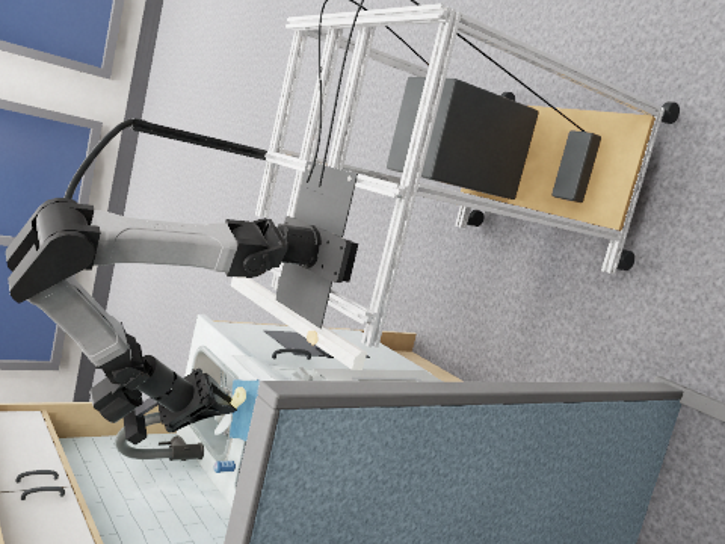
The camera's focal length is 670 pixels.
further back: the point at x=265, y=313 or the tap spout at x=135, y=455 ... the point at x=265, y=313
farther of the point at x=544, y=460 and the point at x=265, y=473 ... the point at x=544, y=460
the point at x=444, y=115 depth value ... 4.4 ft
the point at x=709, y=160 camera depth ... 4.1 ft
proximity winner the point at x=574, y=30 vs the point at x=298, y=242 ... the point at x=298, y=242
